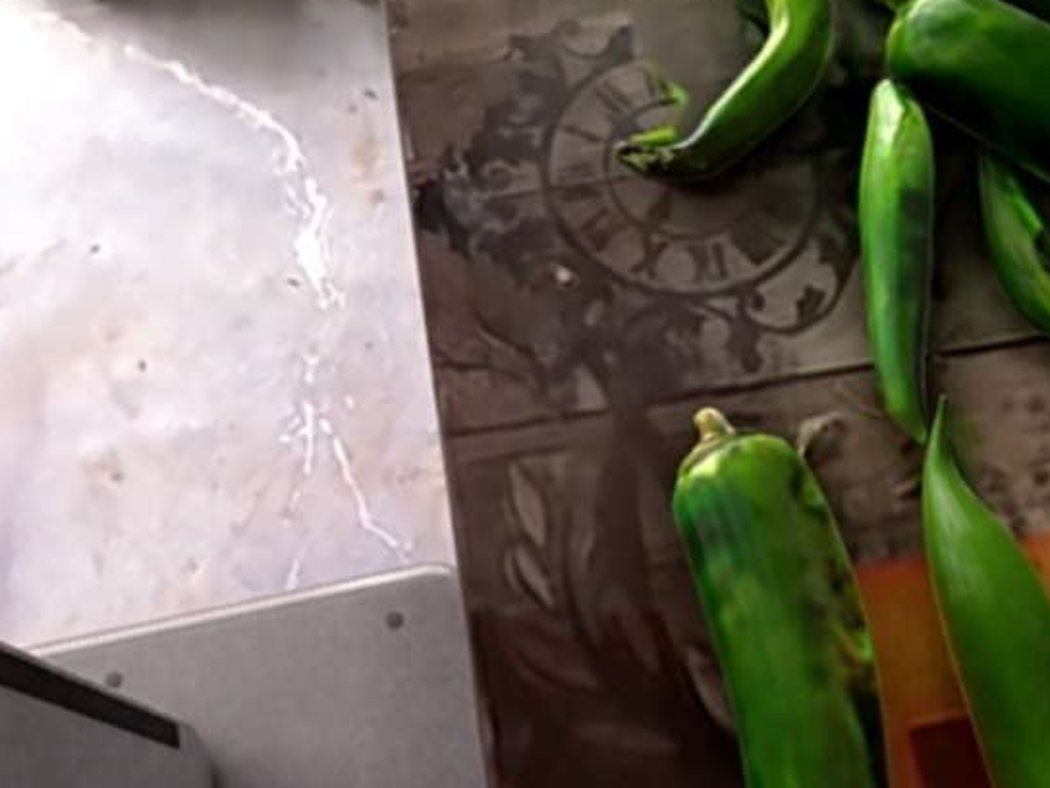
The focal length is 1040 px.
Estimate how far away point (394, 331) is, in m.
1.087
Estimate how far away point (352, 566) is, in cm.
100.0
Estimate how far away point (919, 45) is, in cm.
25.3
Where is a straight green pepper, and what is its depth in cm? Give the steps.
Pixel: (740, 564)
Edge pixels: (729, 702), (878, 666)
Size in the image = sqrt((878 - 729)^2 + (702 - 666)^2) = 153 px
Actual size: about 2.8 cm
Distance from the camera = focal length * actual size / size in the image = 1040 * 2.8 / 153 = 19.0 cm
